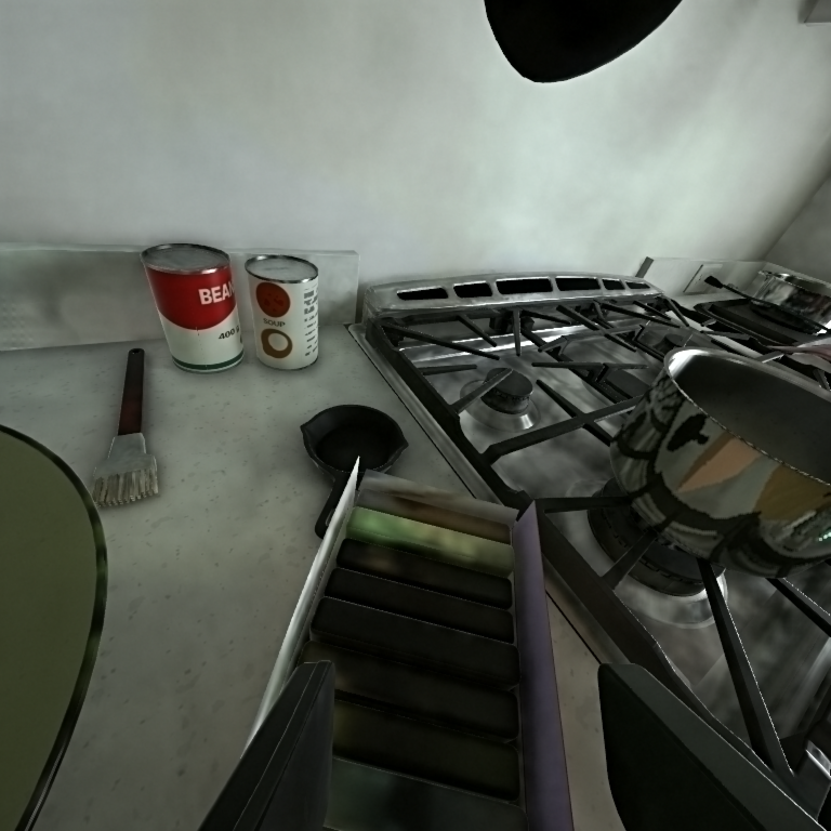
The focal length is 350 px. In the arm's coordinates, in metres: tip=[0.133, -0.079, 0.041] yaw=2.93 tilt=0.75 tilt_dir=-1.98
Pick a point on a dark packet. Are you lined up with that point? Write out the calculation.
Dark packet: at (378, 559)
Going straight down, the gripper lands at: (402, 760)
Offset right in the image: about -0.013 m
Offset up in the image: about 0.063 m
Image right, in the arm's axes = (cos(yaw), sin(yaw)) = (cos(2.93), sin(2.93)) = (-0.978, 0.210)
Image up, in the arm's axes = (-sin(yaw), cos(yaw)) = (-0.210, -0.978)
Move = offset right * image right + offset up * image up = -0.013 * (-0.978, 0.210) + 0.063 * (-0.210, -0.978) = (-0.001, -0.064) m
New position = tip + move = (0.133, -0.079) + (-0.001, -0.064) = (0.132, -0.143) m
Distance to move = sqrt((-0.001)^2 + (-0.064)^2) = 0.064 m
Lined up (within 0.02 m)? 0.064 >= 0.02, so no
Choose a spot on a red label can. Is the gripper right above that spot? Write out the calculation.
Red label can: at (198, 287)
Going straight down, the gripper lands at: (402, 760)
Offset right in the image: about -0.204 m
Offset up in the image: about 0.322 m
Image right, in the arm's axes = (cos(yaw), sin(yaw)) = (cos(2.93), sin(2.93)) = (-0.978, 0.210)
Image up, in the arm's axes = (-sin(yaw), cos(yaw)) = (-0.210, -0.978)
Move = offset right * image right + offset up * image up = -0.204 * (-0.978, 0.210) + 0.322 * (-0.210, -0.978) = (0.132, -0.358) m
New position = tip + move = (0.133, -0.079) + (0.132, -0.358) = (0.265, -0.437) m
Distance to move = sqrt(0.132^2 + (-0.358)^2) = 0.382 m
Lined up (within 0.02 m)? 0.382 >= 0.02, so no
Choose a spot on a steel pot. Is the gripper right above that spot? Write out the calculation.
Steel pot: at (729, 426)
Going straight down, the gripper lands at: (402, 760)
Offset right in the image: about 0.323 m
Offset up in the image: about 0.241 m
Image right, in the arm's axes = (cos(yaw), sin(yaw)) = (cos(2.93), sin(2.93)) = (-0.978, 0.210)
Image up, in the arm's axes = (-sin(yaw), cos(yaw)) = (-0.210, -0.978)
Move = offset right * image right + offset up * image up = 0.323 * (-0.978, 0.210) + 0.241 * (-0.210, -0.978) = (-0.367, -0.168) m
New position = tip + move = (0.133, -0.079) + (-0.367, -0.168) = (-0.234, -0.247) m
Distance to move = sqrt((-0.367)^2 + (-0.168)^2) = 0.404 m
Lined up (within 0.02 m)? 0.404 >= 0.02, so no
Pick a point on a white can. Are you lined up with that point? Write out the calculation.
White can: at (271, 300)
Going straight down, the gripper lands at: (402, 760)
Offset right in the image: about -0.146 m
Offset up in the image: about 0.344 m
Image right, in the arm's axes = (cos(yaw), sin(yaw)) = (cos(2.93), sin(2.93)) = (-0.978, 0.210)
Image up, in the arm's axes = (-sin(yaw), cos(yaw)) = (-0.210, -0.978)
Move = offset right * image right + offset up * image up = -0.146 * (-0.978, 0.210) + 0.344 * (-0.210, -0.978) = (0.071, -0.367) m
New position = tip + move = (0.133, -0.079) + (0.071, -0.367) = (0.204, -0.446) m
Distance to move = sqrt(0.071^2 + (-0.367)^2) = 0.374 m
Lined up (within 0.02 m)? 0.374 >= 0.02, so no
